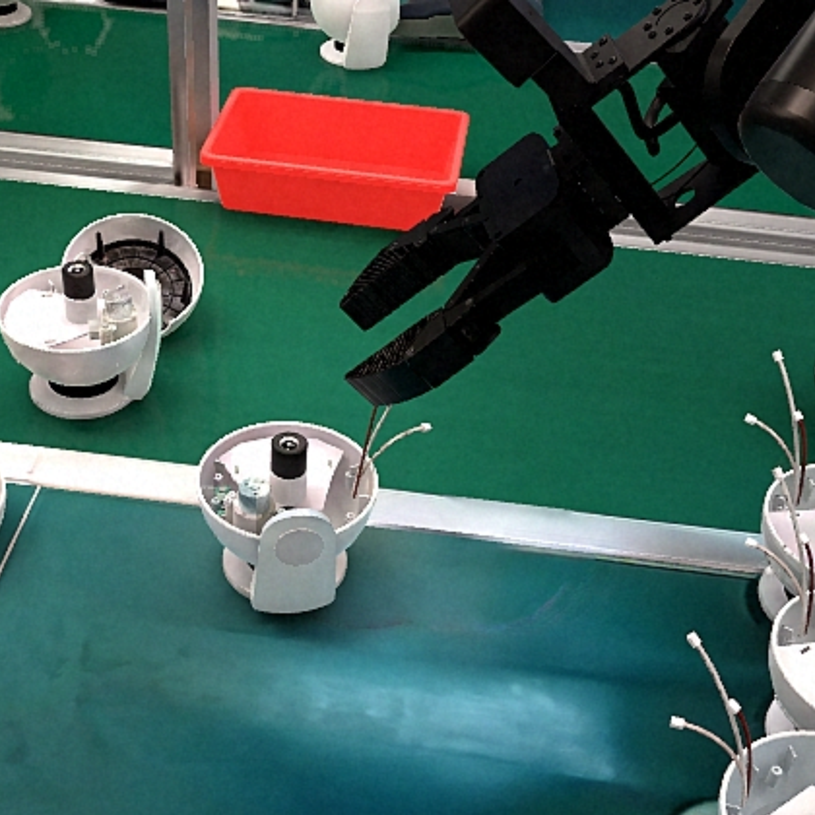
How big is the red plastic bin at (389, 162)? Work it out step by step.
Actual size ≈ 25.1 cm
Edge pixels: (205, 143), (459, 174)
Size in pixels = √((459 − 205)² + (174 − 143)²) = 256 px
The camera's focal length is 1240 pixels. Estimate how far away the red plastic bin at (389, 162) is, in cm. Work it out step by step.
Depth = focal length × actual size ÷ size in pixels = 1240 × 25.1 ÷ 256 = 121.6 cm
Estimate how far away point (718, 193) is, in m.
0.669
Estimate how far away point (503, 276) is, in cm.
66.6
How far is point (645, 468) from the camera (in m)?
0.980
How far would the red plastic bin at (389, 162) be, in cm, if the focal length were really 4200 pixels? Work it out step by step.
Depth = focal length × actual size ÷ size in pixels = 4200 × 25.1 ÷ 256 = 411.8 cm
